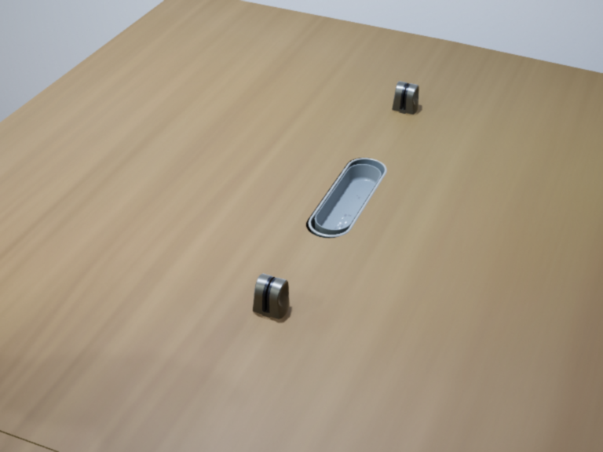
<question>The grey clip at (x=276, y=295) and the grey oval tray at (x=332, y=213): how much farther off is the second one (metres)? Digits only.</question>
<answer>0.26</answer>
<question>in the picture how much farther away pixel (x=384, y=264) is than pixel (x=218, y=392)
Answer in metres. Digits only.</question>
<answer>0.21</answer>
<question>So how far away from us is pixel (x=418, y=437) in this picture (metres)? Digits only.</question>
<answer>1.10</answer>
<question>What's the depth to pixel (x=146, y=280) (metres)? Digits only.</question>
<answer>1.30</answer>
<question>Give the depth of pixel (x=472, y=115) relative to the camera. Answer in metres. Digits only.</question>
<answer>1.70</answer>
